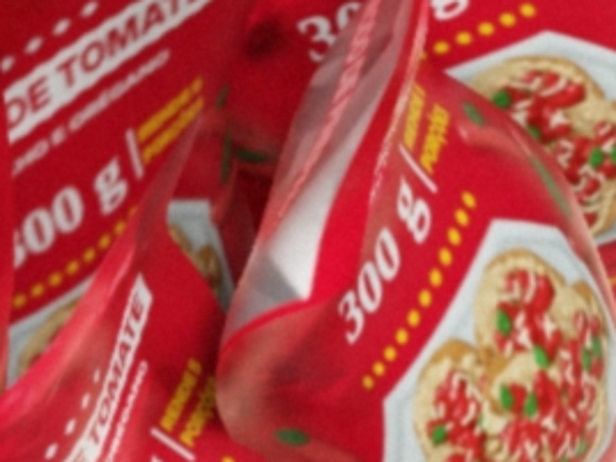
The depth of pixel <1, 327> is 101.0 cm.
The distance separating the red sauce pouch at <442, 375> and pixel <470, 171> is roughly 3.8 cm.
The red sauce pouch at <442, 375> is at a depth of 101.6 cm.
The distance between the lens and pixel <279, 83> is 103.2 cm.
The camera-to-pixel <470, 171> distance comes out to 102.7 cm.
